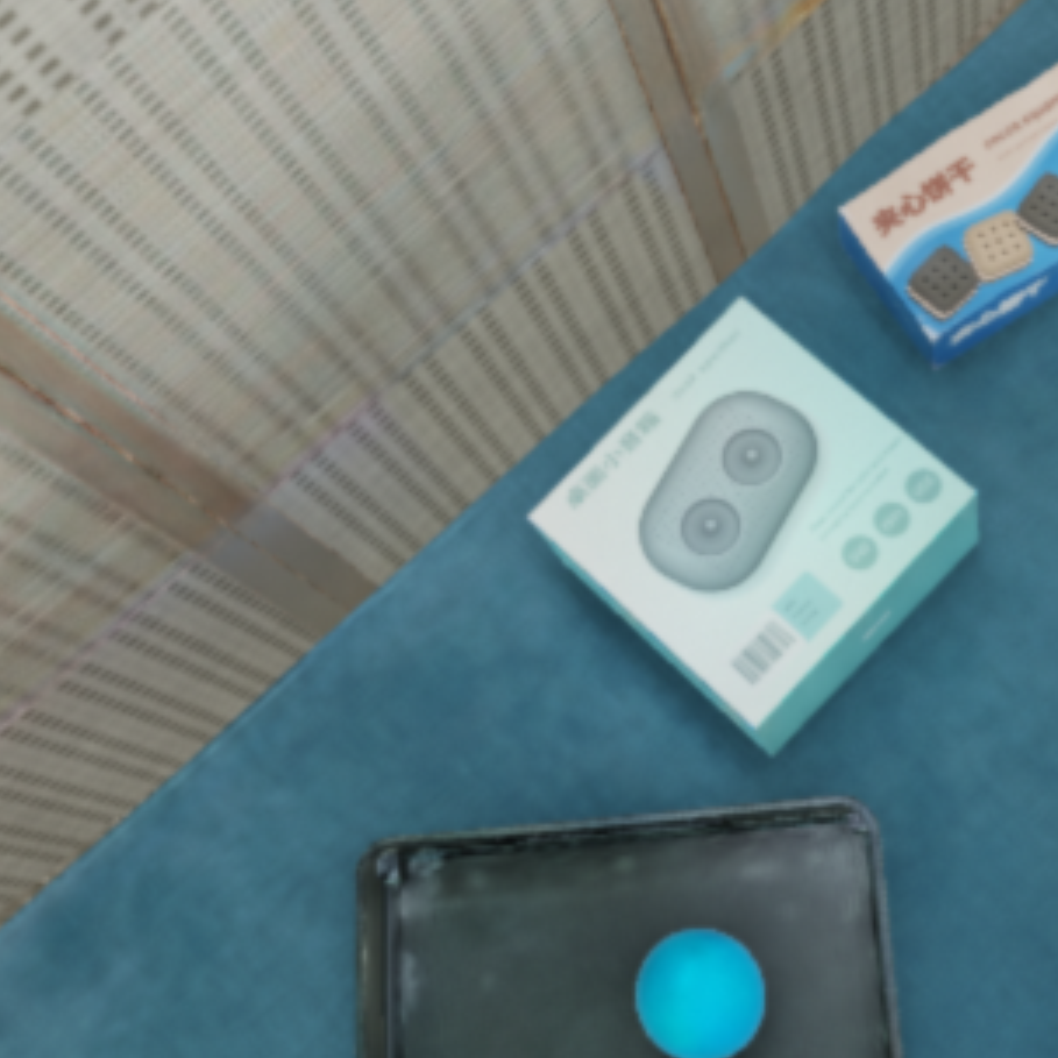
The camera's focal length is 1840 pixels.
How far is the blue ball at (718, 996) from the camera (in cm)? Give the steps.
Physical size: about 6.4 cm
Opposite edges: (635, 996), (764, 996)
Size in pixels = 764 - 635 = 129 px
Distance from the camera = focal length * physical size / size in pixels = 1840 * 6.4 / 129 = 91.3 cm
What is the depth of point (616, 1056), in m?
0.964
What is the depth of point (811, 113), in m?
1.678
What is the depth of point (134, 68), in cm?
102.7
